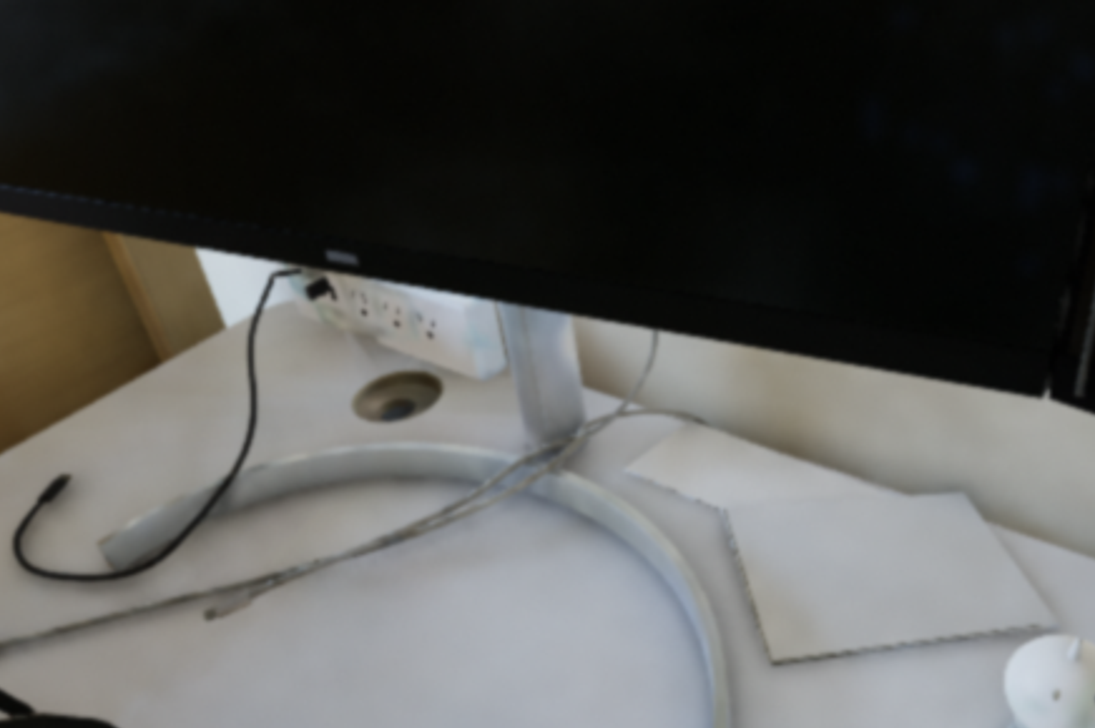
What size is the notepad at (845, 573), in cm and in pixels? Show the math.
Actual size ≈ 14.2 cm
Edge pixels: (746, 587), (1007, 552)
Size in the image = √((1007 - 746)² + (587 - 552)²) = 263 px
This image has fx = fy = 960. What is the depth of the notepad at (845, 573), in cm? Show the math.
Depth = focal length × actual size / size in the image = 960 × 14.2 / 263 = 51.8 cm
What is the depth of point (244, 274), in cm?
94.3
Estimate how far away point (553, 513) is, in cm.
59.3
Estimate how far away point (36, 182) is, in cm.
52.0
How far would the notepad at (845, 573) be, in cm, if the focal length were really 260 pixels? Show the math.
Depth = focal length × actual size / size in the image = 260 × 14.2 / 263 = 14.0 cm
